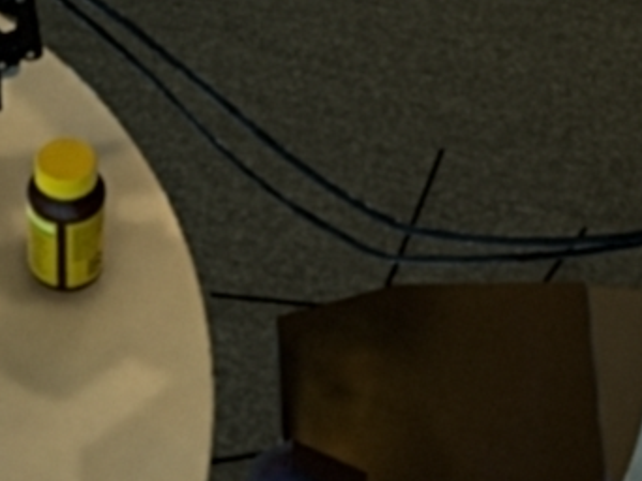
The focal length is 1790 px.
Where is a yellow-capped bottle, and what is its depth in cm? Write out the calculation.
Pixel: (72, 233)
Edge pixels: (28, 232), (105, 232)
Apparent size = 105 − 28 = 77 px
True size ≈ 4.9 cm
Distance from the camera = focal length × true size / apparent size = 1790 × 4.9 / 77 = 113.9 cm
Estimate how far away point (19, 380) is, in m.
1.14
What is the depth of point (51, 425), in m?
1.12
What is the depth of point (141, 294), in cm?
118.9
